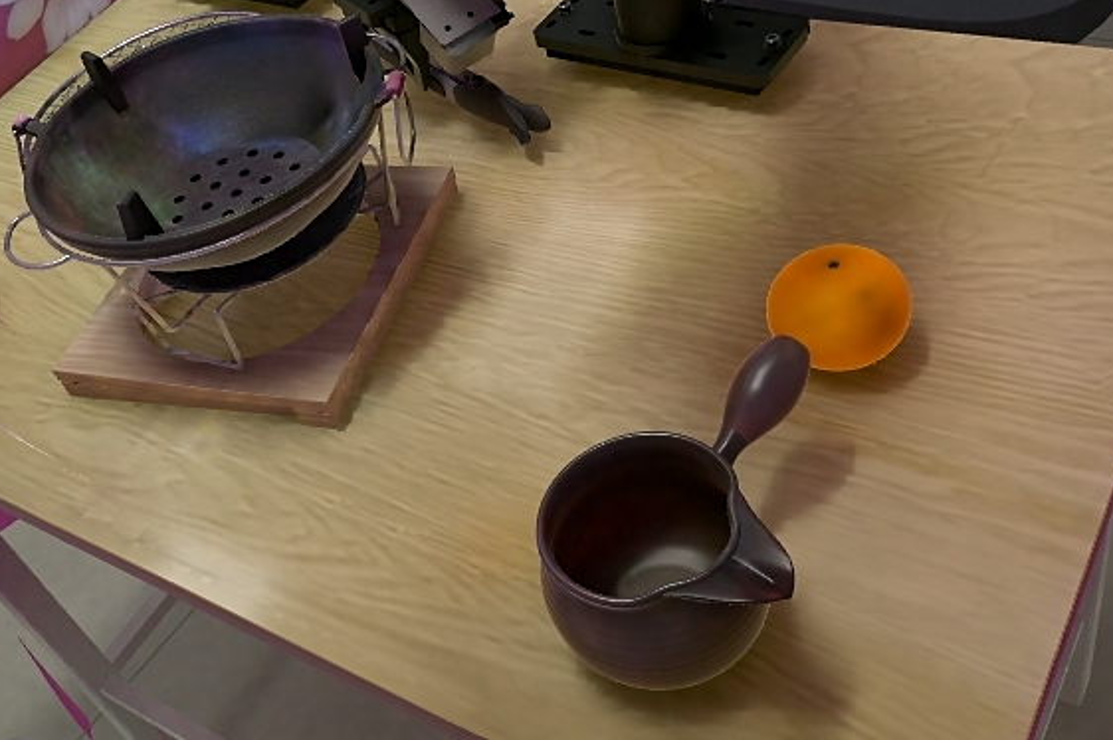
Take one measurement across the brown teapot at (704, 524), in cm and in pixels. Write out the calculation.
Physical size ≈ 10.2 cm
Edges: (647, 431), (764, 623)
Size in the image = √((764 − 647)² + (623 − 431)²) = 225 px
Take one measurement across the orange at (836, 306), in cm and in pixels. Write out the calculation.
Physical size ≈ 7.4 cm
Edges: (766, 306), (910, 306)
Size in the image = 910 − 766 = 144 px
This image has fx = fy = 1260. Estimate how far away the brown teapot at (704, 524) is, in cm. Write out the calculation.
Depth = focal length × physical size ÷ size in the image = 1260 × 10.2 ÷ 225 = 57.1 cm
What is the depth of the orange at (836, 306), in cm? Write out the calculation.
Depth = focal length × physical size ÷ size in the image = 1260 × 7.4 ÷ 144 = 64.8 cm
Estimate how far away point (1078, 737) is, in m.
1.248
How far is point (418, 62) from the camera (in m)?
0.951
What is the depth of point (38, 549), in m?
1.812
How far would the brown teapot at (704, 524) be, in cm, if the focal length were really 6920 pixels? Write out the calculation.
Depth = focal length × physical size ÷ size in the image = 6920 × 10.2 ÷ 225 = 313.7 cm
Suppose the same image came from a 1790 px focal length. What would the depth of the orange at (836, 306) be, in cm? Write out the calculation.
Depth = focal length × physical size ÷ size in the image = 1790 × 7.4 ÷ 144 = 92.0 cm
